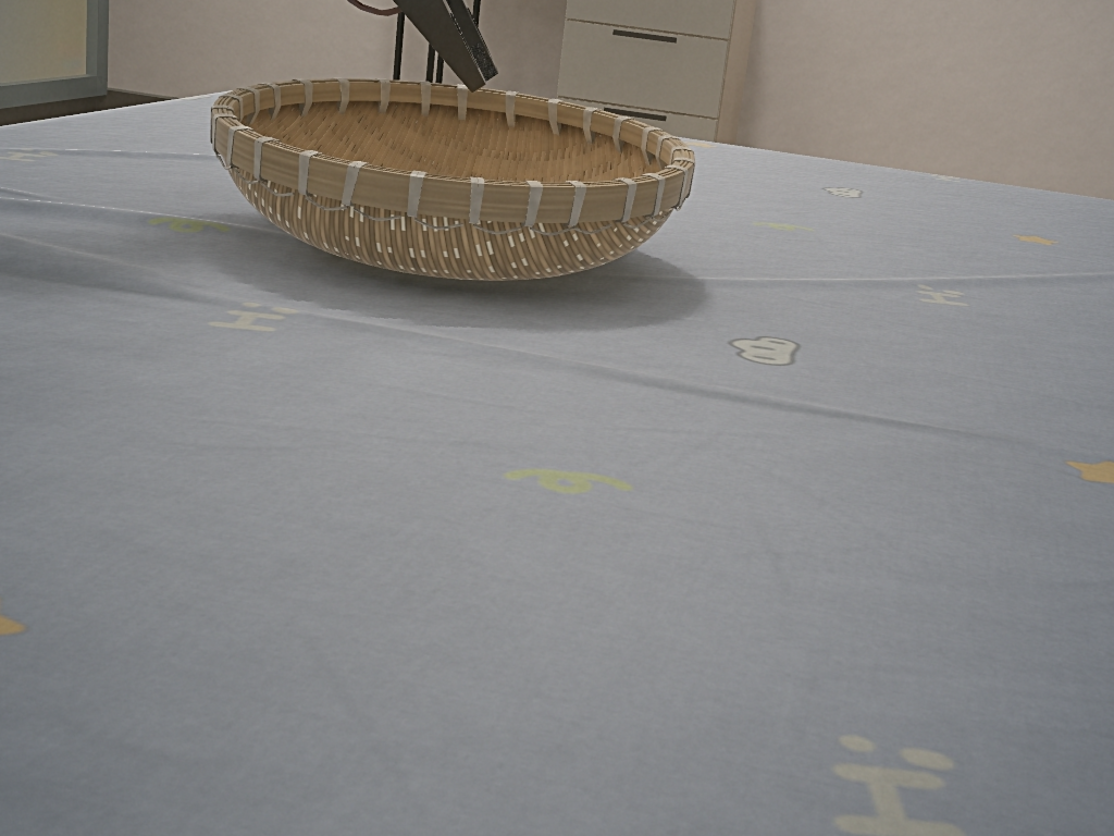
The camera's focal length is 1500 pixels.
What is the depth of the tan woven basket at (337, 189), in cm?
81.9
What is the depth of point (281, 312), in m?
0.726
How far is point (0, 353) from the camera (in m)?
0.619
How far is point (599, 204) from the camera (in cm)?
78.5
